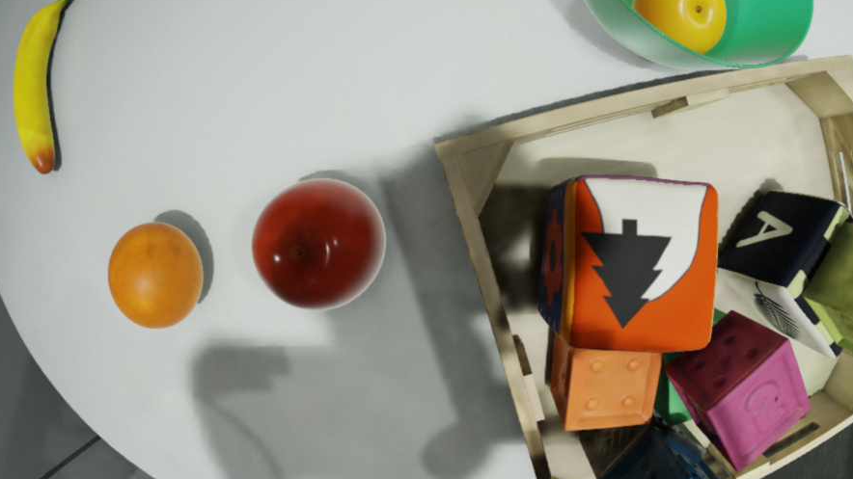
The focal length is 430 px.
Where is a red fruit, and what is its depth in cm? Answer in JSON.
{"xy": [303, 264], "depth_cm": 20.4}
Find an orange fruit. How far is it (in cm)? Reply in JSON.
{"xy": [172, 279], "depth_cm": 22.2}
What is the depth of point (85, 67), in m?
0.252
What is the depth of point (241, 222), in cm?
26.8
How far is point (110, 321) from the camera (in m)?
0.285
